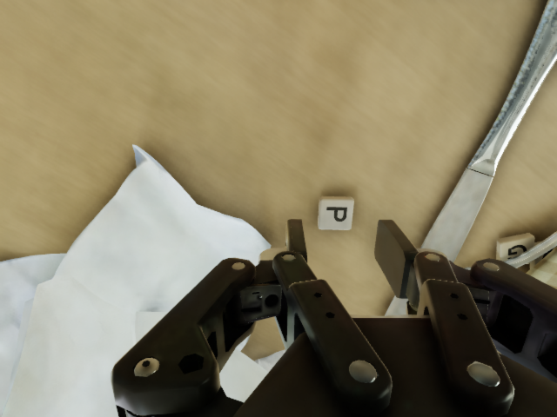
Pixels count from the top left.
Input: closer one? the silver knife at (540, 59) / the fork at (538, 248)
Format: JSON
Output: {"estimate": "silver knife"}
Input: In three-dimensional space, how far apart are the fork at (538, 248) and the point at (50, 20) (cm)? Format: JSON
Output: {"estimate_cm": 27.4}
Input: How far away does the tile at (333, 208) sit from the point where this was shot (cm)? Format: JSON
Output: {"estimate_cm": 18.3}
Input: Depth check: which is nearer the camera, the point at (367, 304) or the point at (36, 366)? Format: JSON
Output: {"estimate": "point at (36, 366)"}
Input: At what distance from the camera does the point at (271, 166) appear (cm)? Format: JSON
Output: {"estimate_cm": 18.0}
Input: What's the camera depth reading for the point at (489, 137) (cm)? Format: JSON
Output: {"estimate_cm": 16.7}
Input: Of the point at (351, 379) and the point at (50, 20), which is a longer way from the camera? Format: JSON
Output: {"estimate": "point at (50, 20)"}
